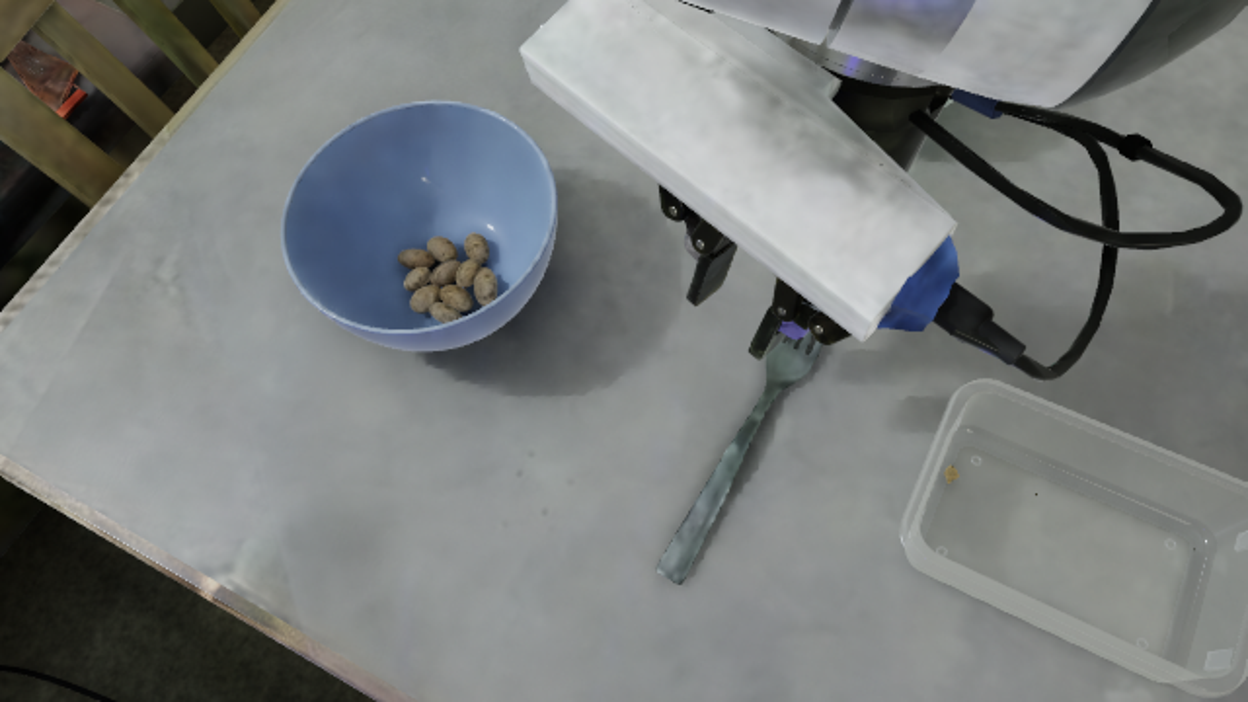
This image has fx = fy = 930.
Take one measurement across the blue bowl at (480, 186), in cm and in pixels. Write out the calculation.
True size: about 15.0 cm
Edge pixels: (280, 226), (555, 226)
Size in the image = 555 - 280 = 275 px
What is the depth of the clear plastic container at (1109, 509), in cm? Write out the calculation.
True size: about 10.4 cm
Edge pixels: (1058, 635), (1138, 438)
Size in the image = sqrt((1138 - 1058)^2 + (635 - 438)^2) = 213 px
Depth = focal length * true size / size in the image = 930 * 10.4 / 213 = 45.4 cm
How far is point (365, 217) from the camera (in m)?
0.558
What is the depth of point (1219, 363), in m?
0.514
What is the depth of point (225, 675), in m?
1.207
